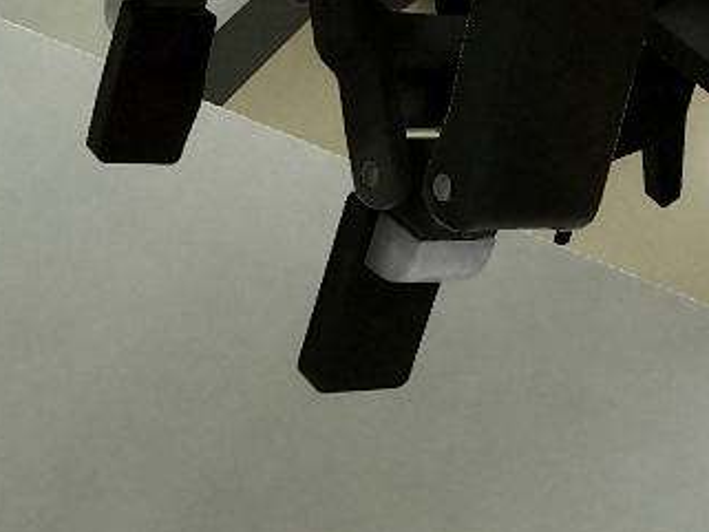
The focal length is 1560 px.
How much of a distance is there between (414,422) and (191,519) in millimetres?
93

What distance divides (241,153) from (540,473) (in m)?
0.20

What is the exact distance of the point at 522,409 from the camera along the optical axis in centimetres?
59.7

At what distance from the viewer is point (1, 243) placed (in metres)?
0.64

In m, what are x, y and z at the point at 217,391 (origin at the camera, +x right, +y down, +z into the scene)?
(-0.052, 0.047, 0.590)

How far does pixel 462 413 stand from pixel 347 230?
33.1cm

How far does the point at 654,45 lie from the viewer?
2.997 ft

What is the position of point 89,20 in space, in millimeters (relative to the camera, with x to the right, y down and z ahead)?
(-288, -267, 1672)

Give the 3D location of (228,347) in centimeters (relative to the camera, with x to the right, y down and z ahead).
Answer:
(-4.9, 3.2, 60.7)

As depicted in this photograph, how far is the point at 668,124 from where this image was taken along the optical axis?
1002mm

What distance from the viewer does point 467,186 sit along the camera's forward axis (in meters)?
0.24

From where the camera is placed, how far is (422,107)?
276 mm

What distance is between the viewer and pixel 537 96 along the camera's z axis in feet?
0.78

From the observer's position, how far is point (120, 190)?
0.67 m

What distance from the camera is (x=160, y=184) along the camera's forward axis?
0.67m
